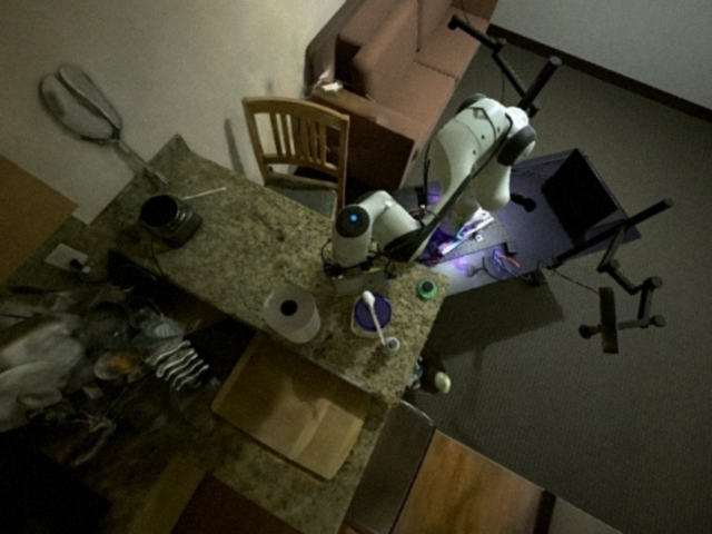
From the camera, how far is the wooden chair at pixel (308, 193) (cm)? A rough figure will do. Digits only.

161

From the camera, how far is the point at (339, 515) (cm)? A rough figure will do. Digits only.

97

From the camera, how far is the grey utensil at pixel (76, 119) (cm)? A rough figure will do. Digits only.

84

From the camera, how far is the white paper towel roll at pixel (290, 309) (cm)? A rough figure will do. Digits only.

90

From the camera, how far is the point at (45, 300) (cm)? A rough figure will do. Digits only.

94

